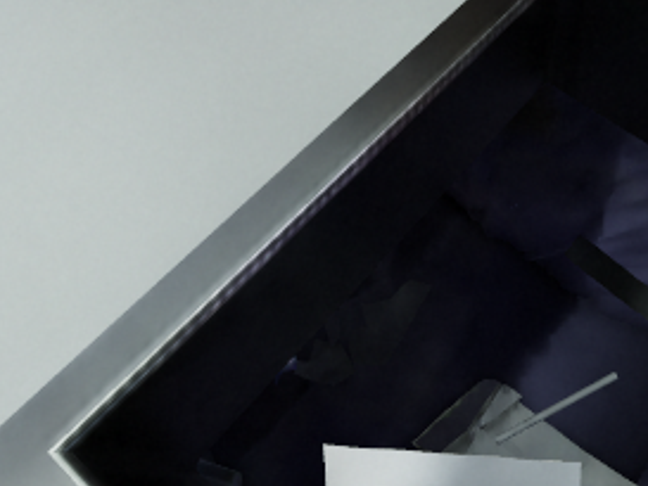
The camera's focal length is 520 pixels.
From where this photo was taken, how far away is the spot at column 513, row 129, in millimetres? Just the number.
420
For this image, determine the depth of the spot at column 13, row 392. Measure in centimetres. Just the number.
16.1
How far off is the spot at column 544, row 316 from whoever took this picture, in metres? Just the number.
0.491
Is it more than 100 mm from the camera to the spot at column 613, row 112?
yes
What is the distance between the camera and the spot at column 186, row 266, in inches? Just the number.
6.6
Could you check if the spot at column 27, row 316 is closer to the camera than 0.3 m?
yes
